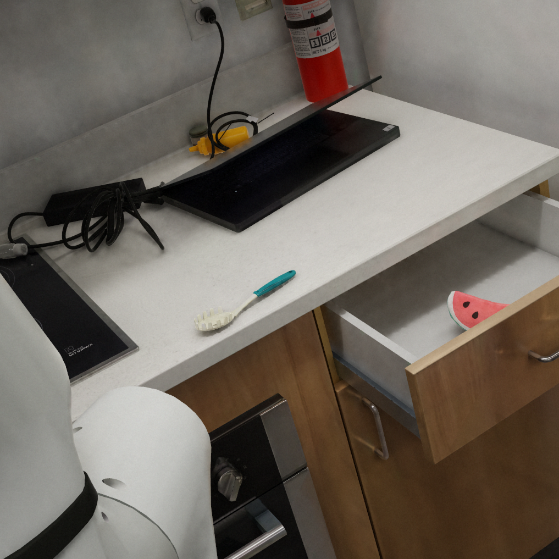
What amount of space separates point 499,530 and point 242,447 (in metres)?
0.633

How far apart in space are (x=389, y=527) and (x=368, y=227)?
0.508 metres

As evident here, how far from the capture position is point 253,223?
150.5 centimetres

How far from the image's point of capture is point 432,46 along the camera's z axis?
1.740m

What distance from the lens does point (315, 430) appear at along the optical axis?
4.689ft

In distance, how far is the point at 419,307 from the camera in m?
1.496

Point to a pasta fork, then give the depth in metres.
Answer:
[215, 320], 1.293 metres

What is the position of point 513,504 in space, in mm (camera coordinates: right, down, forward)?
(412, 398, 1732)

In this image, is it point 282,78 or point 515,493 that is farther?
point 282,78

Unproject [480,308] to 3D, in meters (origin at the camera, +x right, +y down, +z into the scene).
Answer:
(0.280, 0.040, 1.370)

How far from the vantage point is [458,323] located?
1.385 m

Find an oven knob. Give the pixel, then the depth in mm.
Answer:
(224, 482), 1322 mm

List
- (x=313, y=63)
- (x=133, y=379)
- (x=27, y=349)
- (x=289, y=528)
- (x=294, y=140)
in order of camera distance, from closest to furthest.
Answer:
(x=27, y=349), (x=133, y=379), (x=289, y=528), (x=294, y=140), (x=313, y=63)

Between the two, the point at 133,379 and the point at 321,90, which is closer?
the point at 133,379

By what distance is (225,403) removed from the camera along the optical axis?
132.8 centimetres

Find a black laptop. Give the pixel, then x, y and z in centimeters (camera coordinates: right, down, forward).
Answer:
(261, 165), at (-2.9, -19.0, 164.1)

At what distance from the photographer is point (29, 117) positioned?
5.517 ft

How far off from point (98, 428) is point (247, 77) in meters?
1.306

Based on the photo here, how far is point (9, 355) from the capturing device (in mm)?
519

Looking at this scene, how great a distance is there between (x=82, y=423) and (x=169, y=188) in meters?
1.035
